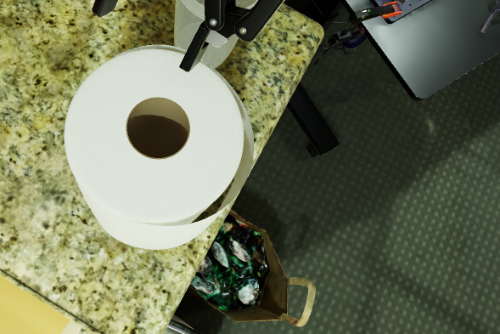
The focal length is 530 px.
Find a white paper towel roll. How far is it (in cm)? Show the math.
Position in the image: (163, 167)
Endpoints: (104, 62), (211, 223)
Size in the image = √((211 - 104)² + (223 - 62)²) = 193 px
True size ≈ 14.4 cm
Depth = focal length × true size / size in the image = 530 × 14.4 / 193 = 39.5 cm
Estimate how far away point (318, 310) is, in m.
1.58
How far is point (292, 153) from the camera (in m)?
1.72
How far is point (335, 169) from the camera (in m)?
1.72
